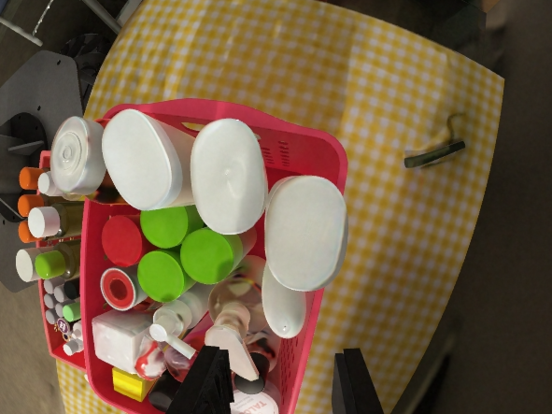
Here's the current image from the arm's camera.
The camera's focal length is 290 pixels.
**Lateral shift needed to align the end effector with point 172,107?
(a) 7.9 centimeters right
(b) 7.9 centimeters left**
(b)

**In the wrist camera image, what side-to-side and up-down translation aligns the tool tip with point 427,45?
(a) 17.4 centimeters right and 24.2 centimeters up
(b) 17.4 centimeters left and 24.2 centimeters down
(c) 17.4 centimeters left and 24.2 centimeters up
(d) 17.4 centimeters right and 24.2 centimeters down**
(a)

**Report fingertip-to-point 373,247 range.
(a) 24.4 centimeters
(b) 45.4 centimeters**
(a)

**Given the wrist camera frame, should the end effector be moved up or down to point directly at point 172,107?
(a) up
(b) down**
(a)

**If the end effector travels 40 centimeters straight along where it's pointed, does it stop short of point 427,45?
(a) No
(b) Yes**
(a)

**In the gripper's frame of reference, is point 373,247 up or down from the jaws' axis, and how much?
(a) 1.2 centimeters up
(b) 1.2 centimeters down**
(b)

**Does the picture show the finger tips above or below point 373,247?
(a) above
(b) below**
(b)

